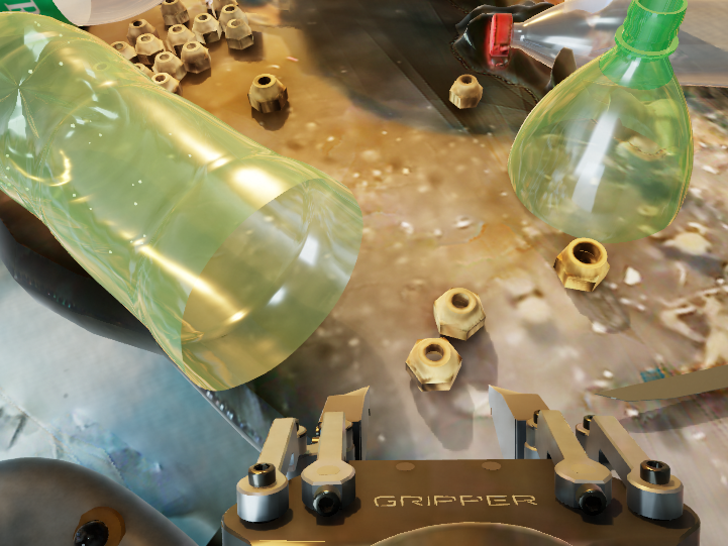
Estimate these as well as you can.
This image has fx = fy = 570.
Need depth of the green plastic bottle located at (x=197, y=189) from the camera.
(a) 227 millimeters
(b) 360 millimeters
(a)
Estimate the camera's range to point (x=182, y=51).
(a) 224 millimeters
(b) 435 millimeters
(b)
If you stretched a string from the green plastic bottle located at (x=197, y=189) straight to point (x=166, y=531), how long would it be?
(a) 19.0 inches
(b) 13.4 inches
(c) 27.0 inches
(c)
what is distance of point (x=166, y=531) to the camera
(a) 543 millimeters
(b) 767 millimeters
(b)
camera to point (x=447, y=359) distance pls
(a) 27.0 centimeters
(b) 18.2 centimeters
(a)
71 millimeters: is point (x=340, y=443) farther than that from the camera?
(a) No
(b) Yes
(b)
